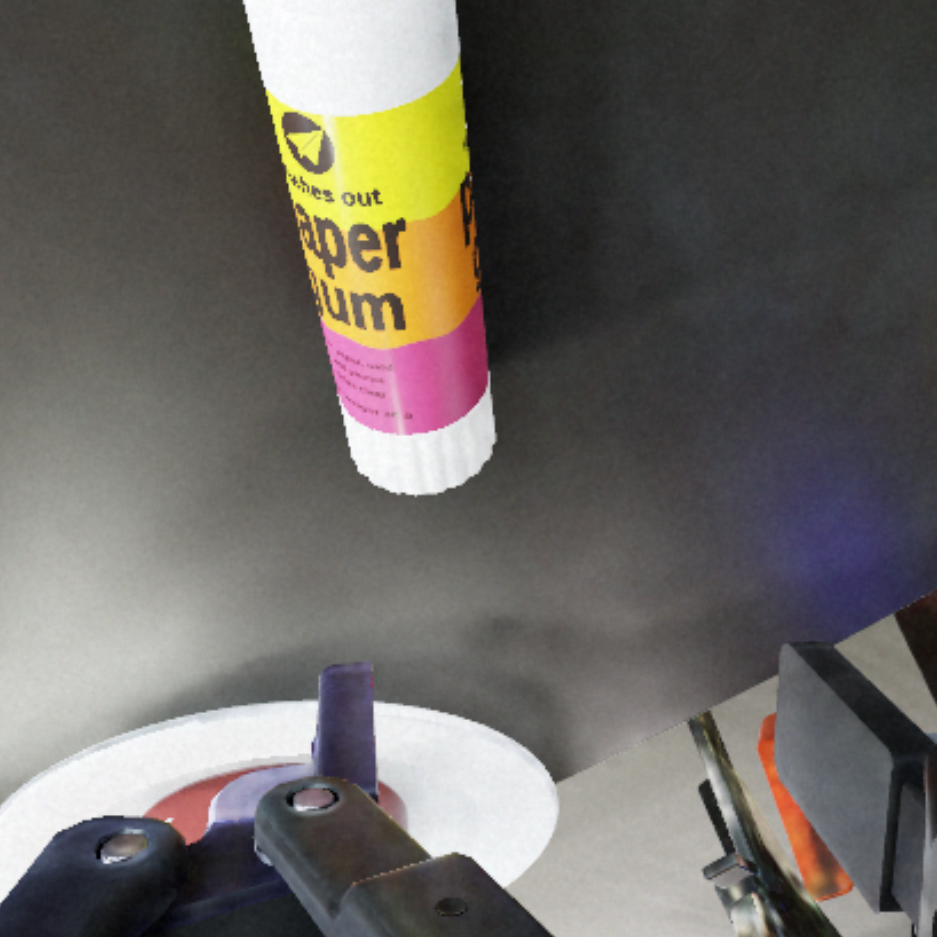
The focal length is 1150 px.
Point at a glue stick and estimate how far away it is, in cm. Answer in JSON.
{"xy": [406, 248], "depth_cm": 18.5}
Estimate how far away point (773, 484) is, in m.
0.297
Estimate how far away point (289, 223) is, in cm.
21.4
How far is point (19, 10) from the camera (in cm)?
17.7
